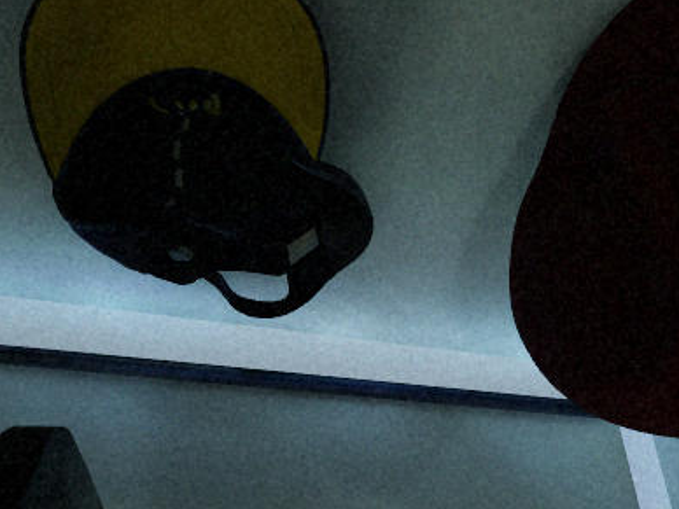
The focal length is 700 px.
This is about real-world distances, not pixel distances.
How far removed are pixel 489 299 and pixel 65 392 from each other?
370 mm

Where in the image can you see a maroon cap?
(601, 224)

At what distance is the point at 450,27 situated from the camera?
42.4 centimetres

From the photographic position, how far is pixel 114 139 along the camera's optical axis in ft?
1.588

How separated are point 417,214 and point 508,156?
0.085 m

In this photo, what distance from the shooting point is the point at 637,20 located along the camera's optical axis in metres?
0.399

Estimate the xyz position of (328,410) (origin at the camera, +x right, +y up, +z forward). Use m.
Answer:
(-0.009, -0.141, 0.633)

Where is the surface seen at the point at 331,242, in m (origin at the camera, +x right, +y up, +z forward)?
(-0.005, 0.009, 0.516)

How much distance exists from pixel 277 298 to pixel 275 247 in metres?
0.088

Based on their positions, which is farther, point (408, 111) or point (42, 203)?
point (42, 203)

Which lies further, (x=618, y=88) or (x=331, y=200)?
(x=331, y=200)

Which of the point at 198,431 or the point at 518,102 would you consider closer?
the point at 518,102

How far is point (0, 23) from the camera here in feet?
1.406

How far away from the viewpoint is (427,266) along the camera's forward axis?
1.942 feet

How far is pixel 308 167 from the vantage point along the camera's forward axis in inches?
17.39

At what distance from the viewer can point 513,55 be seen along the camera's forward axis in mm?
437

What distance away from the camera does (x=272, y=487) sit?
22.73 inches

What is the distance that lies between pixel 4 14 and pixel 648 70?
1.220 feet
